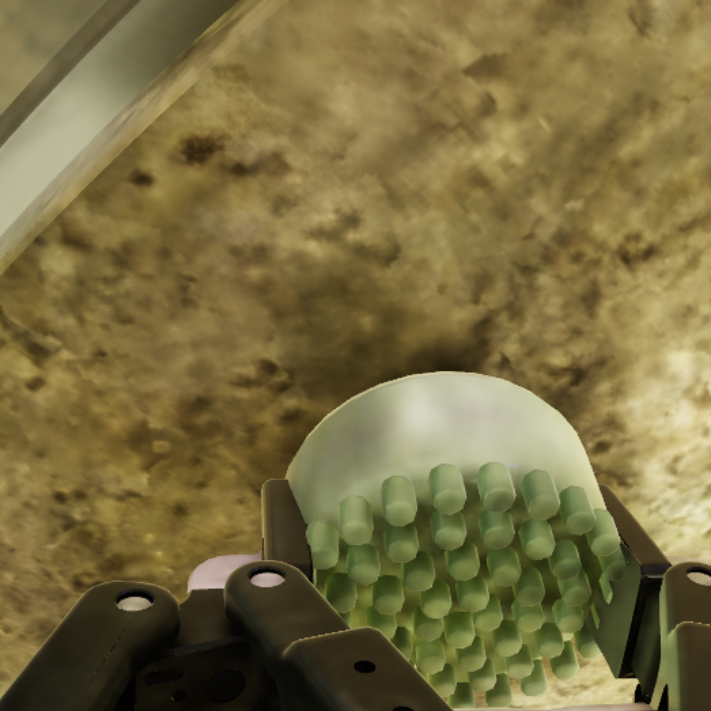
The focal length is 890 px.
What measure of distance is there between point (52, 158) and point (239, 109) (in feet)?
0.280

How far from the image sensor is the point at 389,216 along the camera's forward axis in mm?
155

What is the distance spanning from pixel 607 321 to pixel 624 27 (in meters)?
0.060

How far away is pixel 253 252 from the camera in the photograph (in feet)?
0.515

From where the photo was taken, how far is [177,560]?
0.210 metres

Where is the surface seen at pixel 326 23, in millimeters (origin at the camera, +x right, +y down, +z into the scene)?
(-3, -51, 132)

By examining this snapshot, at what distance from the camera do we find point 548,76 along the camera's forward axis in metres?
0.140

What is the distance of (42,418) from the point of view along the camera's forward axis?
0.176 m

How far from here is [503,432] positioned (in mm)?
143

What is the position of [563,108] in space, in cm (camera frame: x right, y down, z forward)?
(3.5, -4.2, 14.4)

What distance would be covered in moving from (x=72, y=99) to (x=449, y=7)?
0.462 feet

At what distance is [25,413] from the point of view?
175mm

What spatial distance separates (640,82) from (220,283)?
8.2 centimetres

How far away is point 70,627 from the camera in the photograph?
0.344 feet

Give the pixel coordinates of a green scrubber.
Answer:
(464,581)
